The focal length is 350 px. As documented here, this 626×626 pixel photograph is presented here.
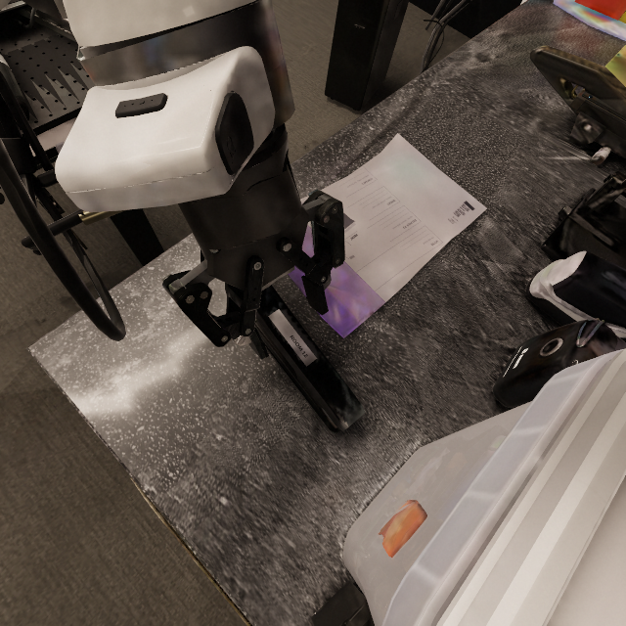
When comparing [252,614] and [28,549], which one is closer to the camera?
[252,614]

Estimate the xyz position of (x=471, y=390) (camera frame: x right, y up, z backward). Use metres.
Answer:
(0.168, -0.082, -0.369)

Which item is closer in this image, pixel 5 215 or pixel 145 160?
pixel 145 160

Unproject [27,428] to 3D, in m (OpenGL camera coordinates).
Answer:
(-0.888, -0.361, -1.084)

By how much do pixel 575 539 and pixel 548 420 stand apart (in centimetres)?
5.3

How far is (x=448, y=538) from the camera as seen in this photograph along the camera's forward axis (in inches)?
4.98

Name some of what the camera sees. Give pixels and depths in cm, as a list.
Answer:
- black stapler (290, 351): 31.7 cm

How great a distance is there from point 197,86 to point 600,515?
190 millimetres

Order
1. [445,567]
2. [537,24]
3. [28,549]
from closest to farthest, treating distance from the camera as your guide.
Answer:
1. [445,567]
2. [537,24]
3. [28,549]

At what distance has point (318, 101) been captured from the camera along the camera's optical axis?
6.025 ft

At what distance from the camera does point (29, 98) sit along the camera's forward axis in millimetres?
602

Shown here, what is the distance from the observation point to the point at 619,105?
0.500 meters

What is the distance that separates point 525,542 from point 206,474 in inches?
10.95

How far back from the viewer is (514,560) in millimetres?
95

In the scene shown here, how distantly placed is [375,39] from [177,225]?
116.0cm

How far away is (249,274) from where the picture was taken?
0.235 m

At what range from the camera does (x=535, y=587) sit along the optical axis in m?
0.088

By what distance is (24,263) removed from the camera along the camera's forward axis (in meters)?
1.307
